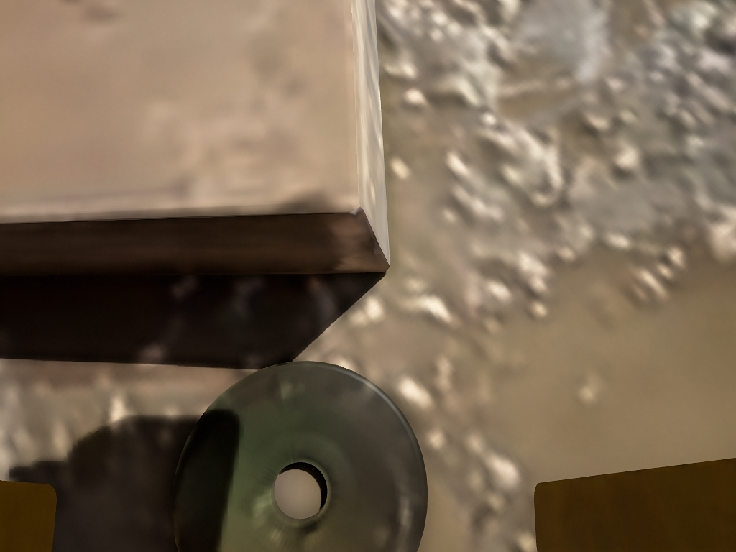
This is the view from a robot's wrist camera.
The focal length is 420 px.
[request] How far into the scene is the surface at <335, 513>, counting from the camera?
[A] 11.9 cm [B] 22.0 cm
[reply] [A]
[request] At what distance from the camera does the grey-green disc at <239, 503> appear?
[A] 24.1 cm [B] 12.1 cm
[reply] [B]
[request] Which one is farther, camera-wise: the surface at <227, 429> or the surface at <206, 168>?
[A] the surface at <206, 168> [B] the surface at <227, 429>
[reply] [B]
